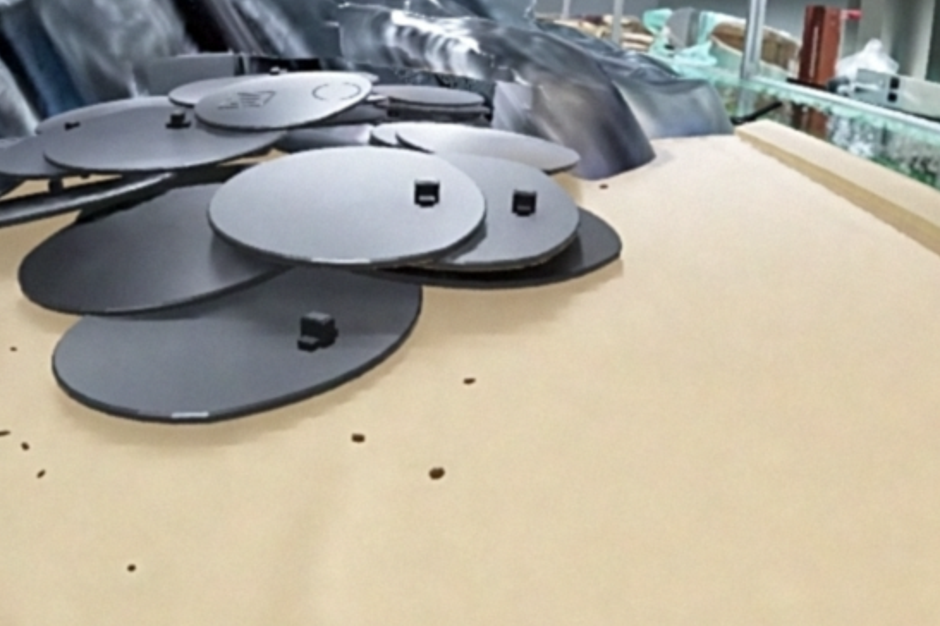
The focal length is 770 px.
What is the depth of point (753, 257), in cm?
16.2
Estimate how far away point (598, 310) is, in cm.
14.0
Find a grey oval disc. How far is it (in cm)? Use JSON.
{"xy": [323, 102], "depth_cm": 21.7}
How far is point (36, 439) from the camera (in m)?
0.092
